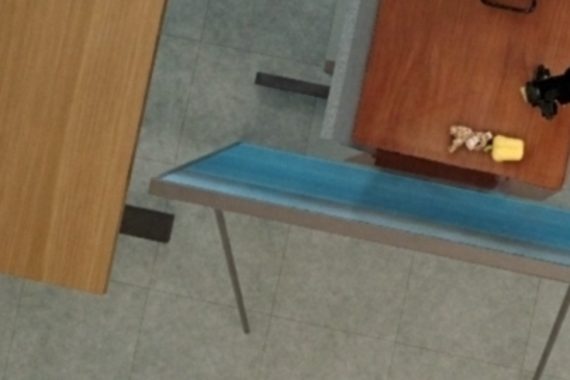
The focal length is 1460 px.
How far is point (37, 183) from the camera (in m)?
2.76
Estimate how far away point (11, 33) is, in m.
2.77
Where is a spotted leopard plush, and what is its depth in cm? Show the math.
Location: (462, 137)
Endpoints: (456, 139), (491, 139)
Apparent size = 491 - 456 = 35 px
Real size ~ 6.4 cm
Distance from the camera = focal length * real size / apparent size = 1460 * 6.4 / 35 = 267.0 cm
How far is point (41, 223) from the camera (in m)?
2.76
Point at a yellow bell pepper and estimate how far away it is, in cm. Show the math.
Location: (514, 148)
Endpoints: (485, 147), (523, 147)
Apparent size = 523 - 485 = 38 px
Real size ~ 6.8 cm
Distance from the camera = focal length * real size / apparent size = 1460 * 6.8 / 38 = 261.3 cm
